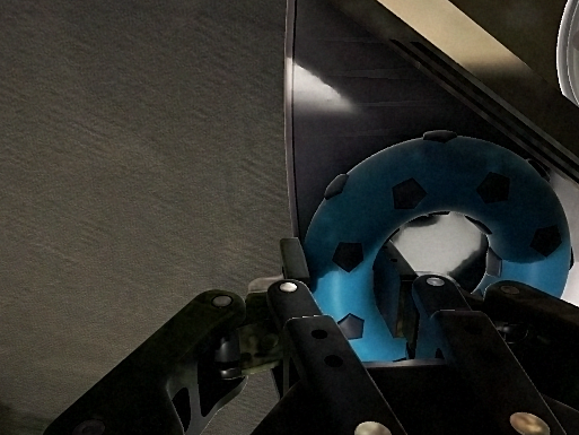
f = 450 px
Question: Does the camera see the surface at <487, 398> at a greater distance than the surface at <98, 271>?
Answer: No.

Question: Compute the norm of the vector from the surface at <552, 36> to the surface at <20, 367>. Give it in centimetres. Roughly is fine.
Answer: Looks like 172 centimeters.

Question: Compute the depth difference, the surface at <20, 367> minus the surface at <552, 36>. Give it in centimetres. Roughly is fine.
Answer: It's 131 centimeters deeper.

